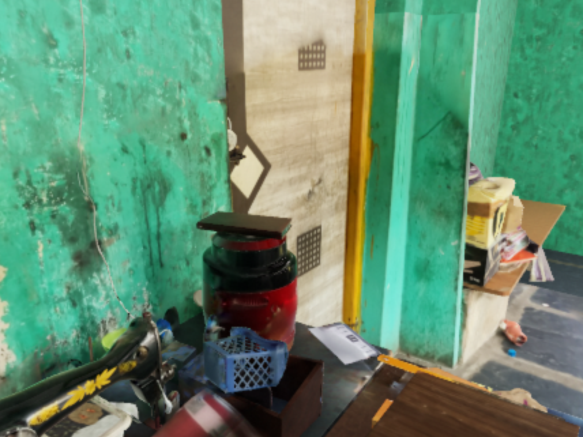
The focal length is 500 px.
When the flat rectangular packet located at (338, 335) and the small blue plastic basket located at (221, 365) are compared by distance to the camera, the closer is the small blue plastic basket.
The distance between the lens and the dark brown rectangular slab located at (273, 230) is 95.3 cm.
Of the spot at pixel (507, 433) and the spot at pixel (145, 106), the camera is farther from the spot at pixel (145, 106).
The spot at pixel (55, 40) sits 84.7 cm from the camera.
The distance between the lens and the spot at pixel (61, 119) is 87.8 cm.
The picture puts the spot at pixel (266, 418) at a depth of 77.4 cm.
